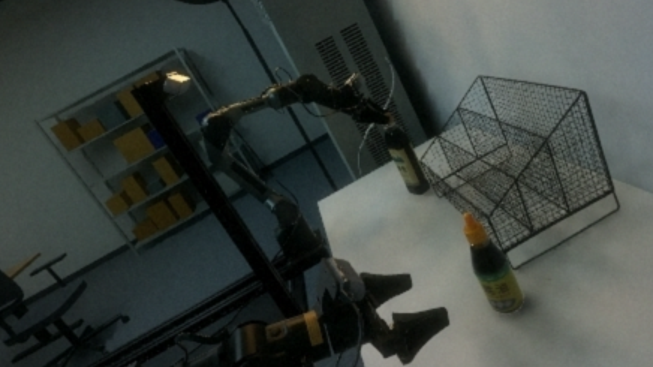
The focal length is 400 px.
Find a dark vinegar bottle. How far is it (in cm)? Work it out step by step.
Pixel: (409, 170)
Endpoints: (389, 124), (422, 194)
Size in the image = sqrt((422 - 389)^2 + (194 - 124)^2) = 77 px
True size: about 21.7 cm
Distance from the camera = focal length * true size / size in the image = 400 * 21.7 / 77 = 112.7 cm
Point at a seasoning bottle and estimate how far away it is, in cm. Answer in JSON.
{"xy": [490, 273], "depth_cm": 59.7}
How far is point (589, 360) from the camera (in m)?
0.507
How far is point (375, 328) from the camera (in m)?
0.465
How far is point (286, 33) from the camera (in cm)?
141.7
